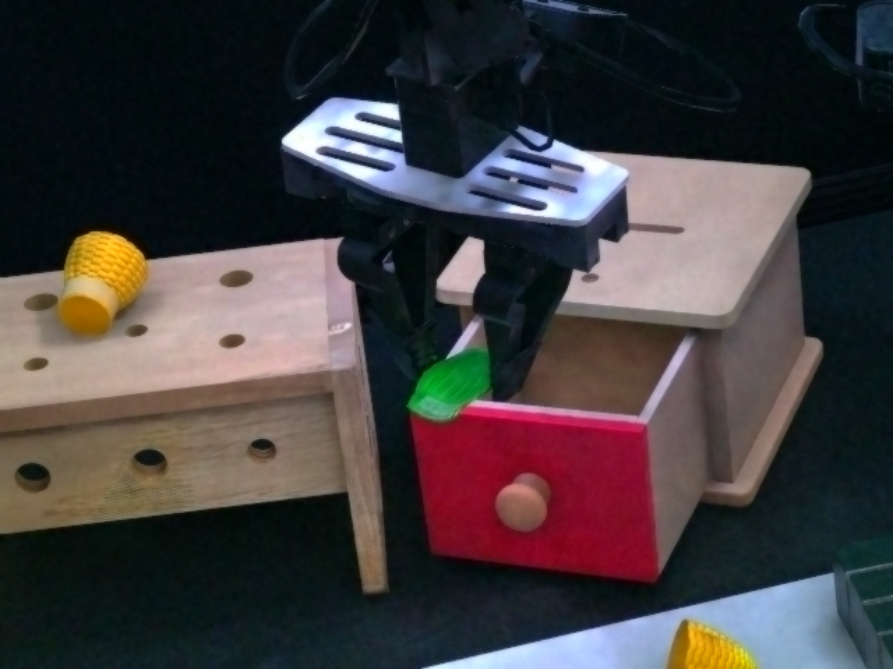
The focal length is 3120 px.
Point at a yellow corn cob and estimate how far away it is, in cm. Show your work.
Position in the image: (96, 262)
Edges: (67, 326), (125, 238)
Size in pixels = sqrt((125 - 67)^2 + (326 - 238)^2) = 105 px
Physical size ≈ 5.0 cm
Depth = focal length * physical size / size in pixels = 3120 * 5.0 / 105 = 148.6 cm
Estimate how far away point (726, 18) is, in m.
1.71
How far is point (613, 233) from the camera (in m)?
1.28
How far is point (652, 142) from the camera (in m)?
1.73
